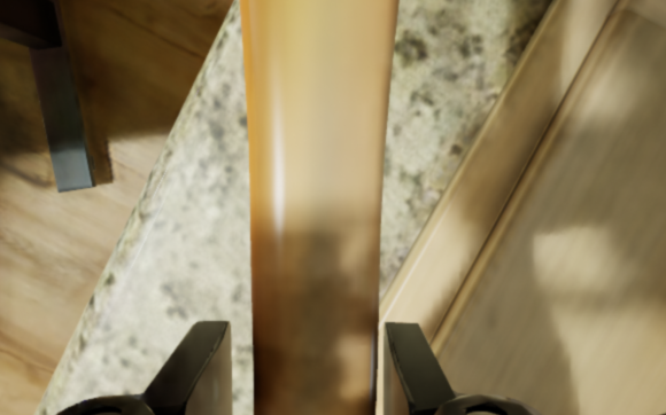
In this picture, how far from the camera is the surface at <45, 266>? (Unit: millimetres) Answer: 1127 mm
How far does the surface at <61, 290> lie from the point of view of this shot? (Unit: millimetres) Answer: 1133 mm
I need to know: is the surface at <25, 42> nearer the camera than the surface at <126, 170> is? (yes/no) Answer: yes
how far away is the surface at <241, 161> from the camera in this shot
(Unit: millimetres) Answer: 258 mm
